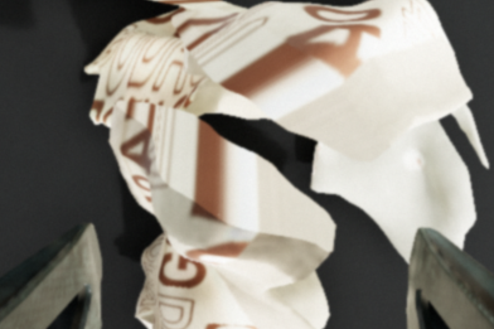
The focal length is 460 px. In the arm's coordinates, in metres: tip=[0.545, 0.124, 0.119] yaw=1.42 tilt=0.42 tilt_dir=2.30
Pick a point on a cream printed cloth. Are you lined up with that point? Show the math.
Cream printed cloth: pixel (410, 78)
Where the gripper would land: (227, 203)
Error right in the image ≈ 0.032 m
Error up in the image ≈ 0.038 m
Image right, in the arm's axes = (cos(yaw), sin(yaw)) = (cos(1.42), sin(1.42)) = (0.150, 0.989)
Image up, in the arm's axes = (-sin(yaw), cos(yaw)) = (-0.989, 0.150)
Move = error right · image right + error up · image up = 0.032 · (0.150, 0.989) + 0.038 · (-0.989, 0.150) = (-0.033, 0.037) m
Goal = tip + move = (0.545, 0.124) + (-0.033, 0.037) = (0.512, 0.161) m
Length of the move = √((-0.033)² + 0.037²) = 0.050 m
Lined up (within 0.02 m)? 0.050 ≥ 0.02, so no
